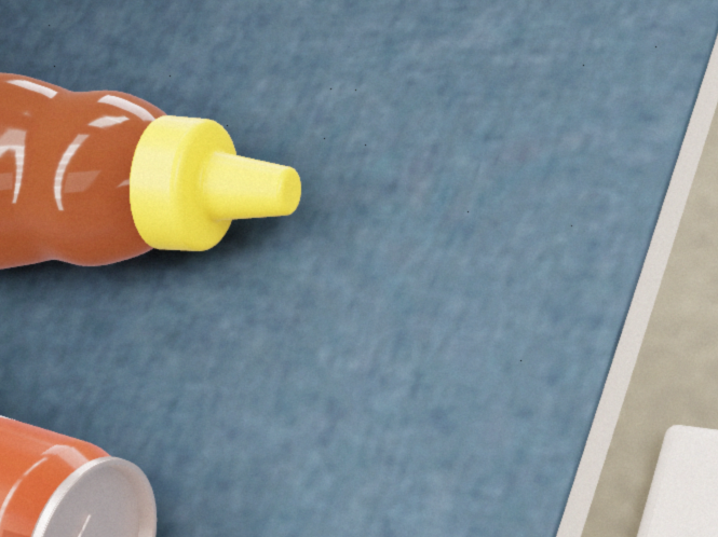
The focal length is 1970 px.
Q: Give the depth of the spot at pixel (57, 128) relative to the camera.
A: 0.595 m
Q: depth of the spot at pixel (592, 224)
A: 0.568 m
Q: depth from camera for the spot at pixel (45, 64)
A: 0.684 m
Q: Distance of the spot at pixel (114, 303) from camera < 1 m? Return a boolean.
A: true
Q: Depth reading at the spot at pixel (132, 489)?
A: 0.539 m
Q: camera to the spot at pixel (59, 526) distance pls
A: 0.514 m
